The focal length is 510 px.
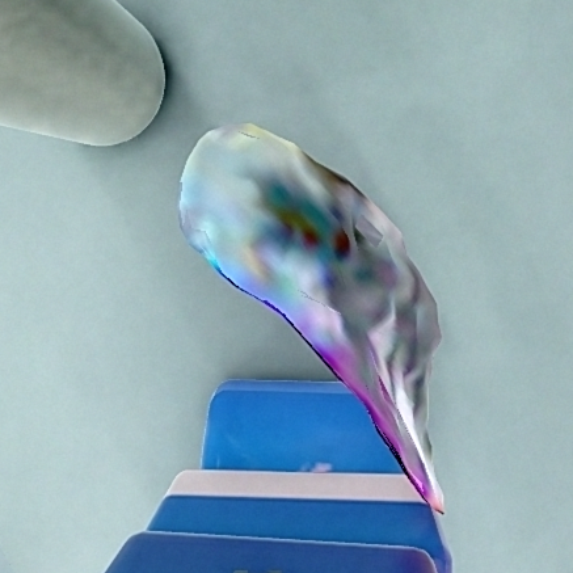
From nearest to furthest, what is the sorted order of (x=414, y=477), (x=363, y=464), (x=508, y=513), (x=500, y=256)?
(x=414, y=477) < (x=363, y=464) < (x=500, y=256) < (x=508, y=513)

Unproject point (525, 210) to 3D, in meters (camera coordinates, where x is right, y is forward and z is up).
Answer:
(0.110, 0.241, 0.035)

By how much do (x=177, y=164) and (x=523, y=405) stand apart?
0.678 feet

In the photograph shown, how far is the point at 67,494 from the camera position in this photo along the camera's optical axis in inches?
11.33

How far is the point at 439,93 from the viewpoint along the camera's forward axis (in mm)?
235

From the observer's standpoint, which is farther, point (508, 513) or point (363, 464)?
point (508, 513)

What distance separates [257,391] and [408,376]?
0.080 metres

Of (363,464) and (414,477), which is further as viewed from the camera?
(363,464)

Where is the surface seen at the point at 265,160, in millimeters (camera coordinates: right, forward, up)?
(-7, 177, 44)

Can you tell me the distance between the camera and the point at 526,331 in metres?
0.250

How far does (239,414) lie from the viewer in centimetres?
23.8

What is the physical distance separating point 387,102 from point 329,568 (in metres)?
0.191

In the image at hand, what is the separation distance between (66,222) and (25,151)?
0.134ft

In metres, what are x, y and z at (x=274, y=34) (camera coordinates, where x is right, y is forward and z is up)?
(-0.006, 0.237, 0.118)

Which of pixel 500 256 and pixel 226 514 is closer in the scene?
pixel 226 514

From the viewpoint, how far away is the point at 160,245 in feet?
0.849

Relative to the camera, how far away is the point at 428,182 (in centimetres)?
24.2

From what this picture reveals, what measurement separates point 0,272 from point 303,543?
208mm

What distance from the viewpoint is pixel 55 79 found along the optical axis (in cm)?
15.7

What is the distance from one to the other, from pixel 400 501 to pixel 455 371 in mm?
83

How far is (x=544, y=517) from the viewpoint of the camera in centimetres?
26.5

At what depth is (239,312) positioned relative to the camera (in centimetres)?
26.1

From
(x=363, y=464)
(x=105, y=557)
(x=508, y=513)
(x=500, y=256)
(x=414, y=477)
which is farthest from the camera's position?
(x=105, y=557)
